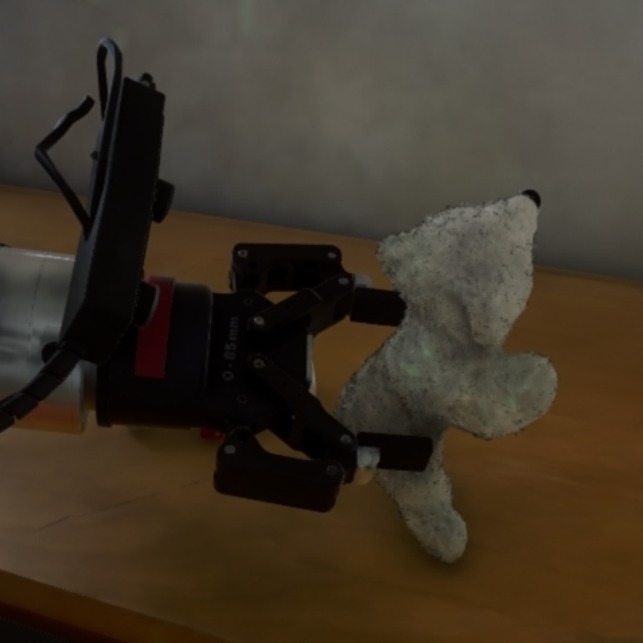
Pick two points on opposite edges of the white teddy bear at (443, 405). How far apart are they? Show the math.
True size ~ 17.8 cm
Edge pixels: (411, 531), (497, 197)
Size in the image = sqrt((497 - 411)**2 + (531 - 197)**2) = 345 px
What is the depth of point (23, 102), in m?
1.033
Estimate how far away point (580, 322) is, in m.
0.798
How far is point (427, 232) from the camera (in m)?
0.486
